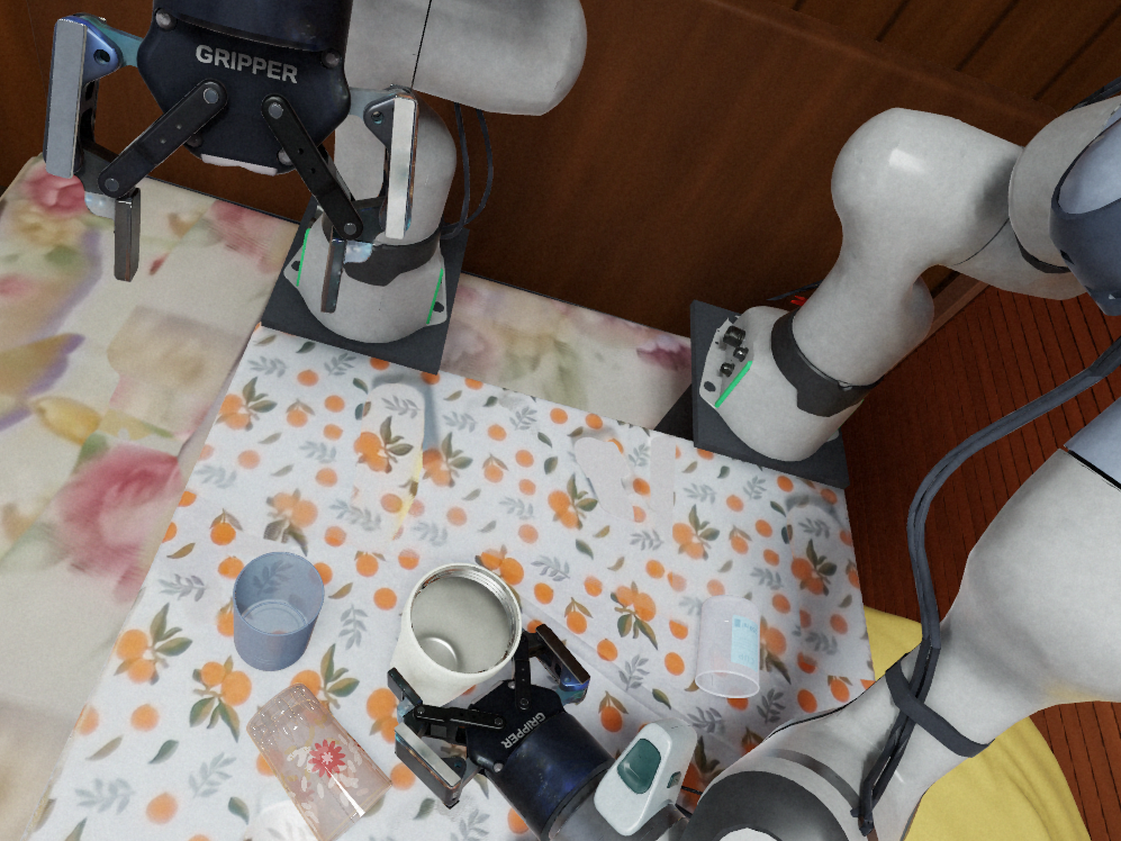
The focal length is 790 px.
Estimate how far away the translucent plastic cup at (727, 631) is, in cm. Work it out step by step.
True size ≈ 9.6 cm
Endpoints: (727, 595), (727, 696)
Apparent size = 696 - 595 = 101 px
Depth = focal length * true size / apparent size = 790 * 9.6 / 101 = 75.1 cm
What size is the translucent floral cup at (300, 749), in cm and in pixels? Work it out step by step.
True size ≈ 12.0 cm
Endpoints: (262, 706), (360, 818)
Apparent size = sqrt((360 - 262)^2 + (818 - 706)^2) = 149 px
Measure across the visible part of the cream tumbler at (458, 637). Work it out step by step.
True size ≈ 8.5 cm
Endpoints: (411, 591), (495, 674)
Apparent size = sqrt((495 - 411)^2 + (674 - 591)^2) = 118 px
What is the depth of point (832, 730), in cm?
51.8
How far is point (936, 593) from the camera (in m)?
1.36
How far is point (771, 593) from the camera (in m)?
0.84
